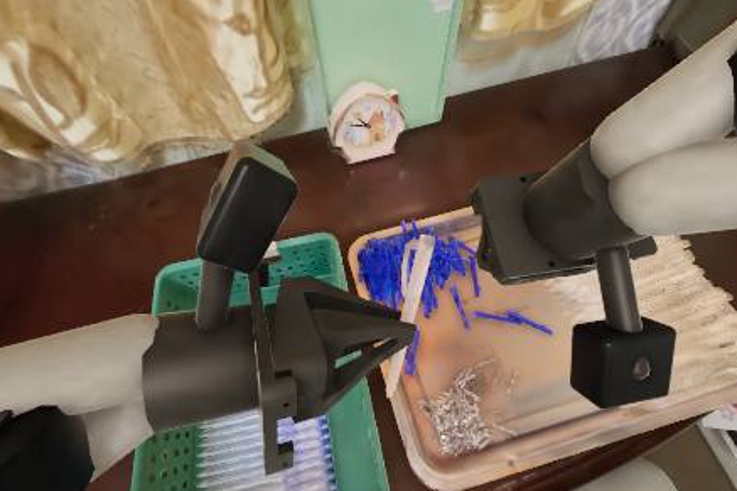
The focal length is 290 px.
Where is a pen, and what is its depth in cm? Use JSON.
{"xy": [255, 490], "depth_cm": 29.1}
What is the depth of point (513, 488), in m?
0.289
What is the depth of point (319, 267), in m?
0.383
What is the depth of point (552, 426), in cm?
30.5
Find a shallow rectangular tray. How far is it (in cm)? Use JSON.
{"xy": [552, 400], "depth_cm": 31.4}
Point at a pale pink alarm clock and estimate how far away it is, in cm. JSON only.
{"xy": [370, 130], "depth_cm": 45.7}
